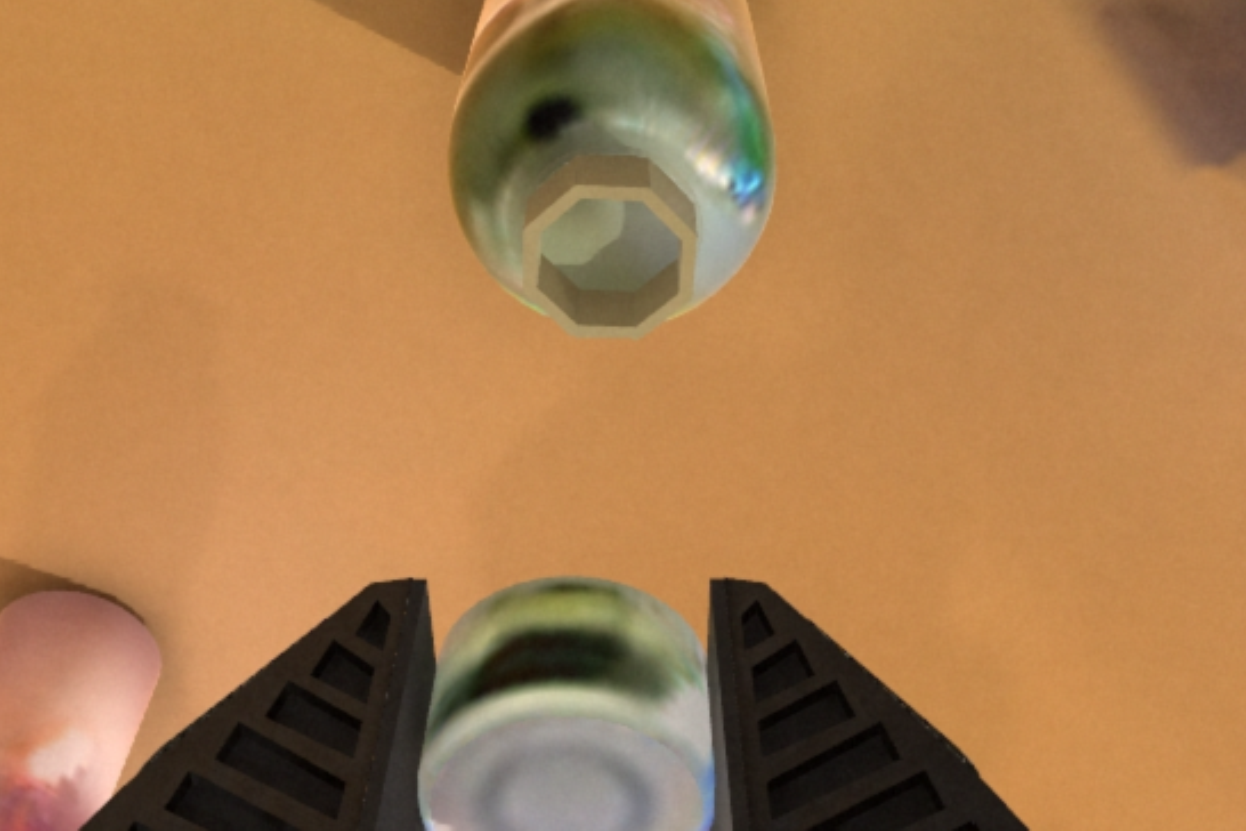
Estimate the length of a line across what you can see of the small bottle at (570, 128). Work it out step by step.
True size ~ 3.5 cm
Edge pixels: (450, 128), (773, 128)
Size in the image = 773 - 450 = 323 px
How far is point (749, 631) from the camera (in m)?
0.10
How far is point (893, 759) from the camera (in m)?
0.09
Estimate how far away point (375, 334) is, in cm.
22.4
